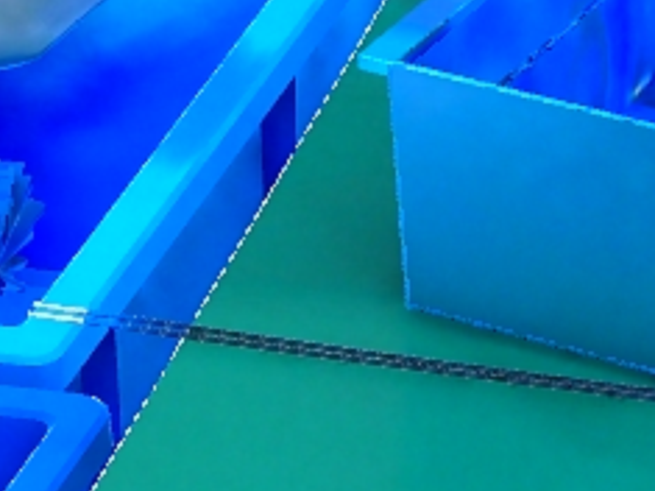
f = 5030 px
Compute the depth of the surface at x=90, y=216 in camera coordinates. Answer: Around 1.9 m.
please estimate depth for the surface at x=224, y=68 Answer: 1.6 m.
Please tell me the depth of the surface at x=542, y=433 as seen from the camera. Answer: It's about 1.4 m away.
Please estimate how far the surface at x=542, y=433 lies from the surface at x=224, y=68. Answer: The distance is about 0.3 m.
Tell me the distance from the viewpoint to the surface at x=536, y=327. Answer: Approximately 1.4 m.
